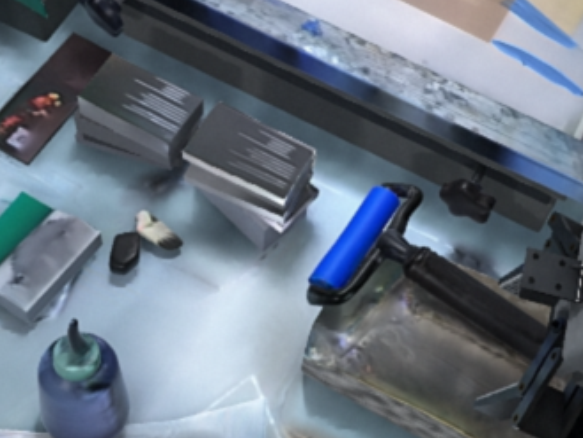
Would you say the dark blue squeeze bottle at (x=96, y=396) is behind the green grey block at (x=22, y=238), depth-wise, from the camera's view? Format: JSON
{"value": false}

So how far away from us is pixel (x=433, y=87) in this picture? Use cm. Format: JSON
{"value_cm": 84.8}

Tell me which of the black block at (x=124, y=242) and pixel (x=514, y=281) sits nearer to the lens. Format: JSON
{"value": "pixel (x=514, y=281)"}

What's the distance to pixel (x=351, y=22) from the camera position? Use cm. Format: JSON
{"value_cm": 90.6}

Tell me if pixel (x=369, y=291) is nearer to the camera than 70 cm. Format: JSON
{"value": false}

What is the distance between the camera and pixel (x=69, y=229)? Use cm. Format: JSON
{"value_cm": 88.2}

